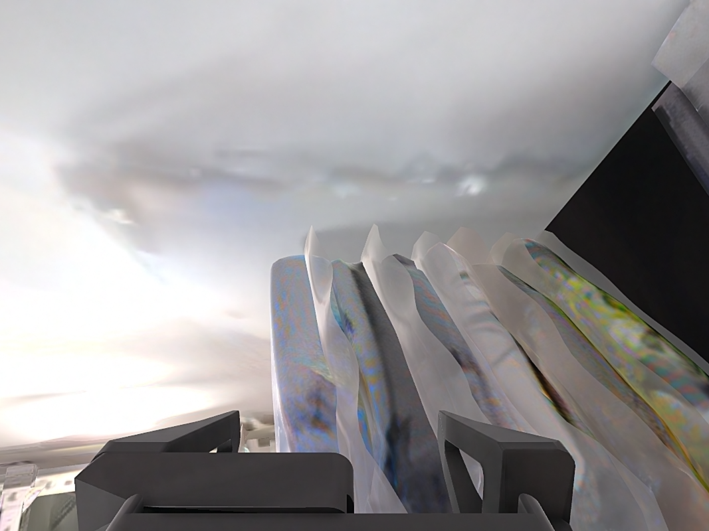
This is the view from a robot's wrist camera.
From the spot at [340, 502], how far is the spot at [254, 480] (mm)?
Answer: 24 mm
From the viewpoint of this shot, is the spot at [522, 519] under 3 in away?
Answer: no
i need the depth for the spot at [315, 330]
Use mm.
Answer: 293 mm
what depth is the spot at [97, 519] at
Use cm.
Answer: 12.1 cm
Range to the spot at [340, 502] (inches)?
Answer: 4.4 in
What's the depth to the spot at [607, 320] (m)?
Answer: 0.288 m
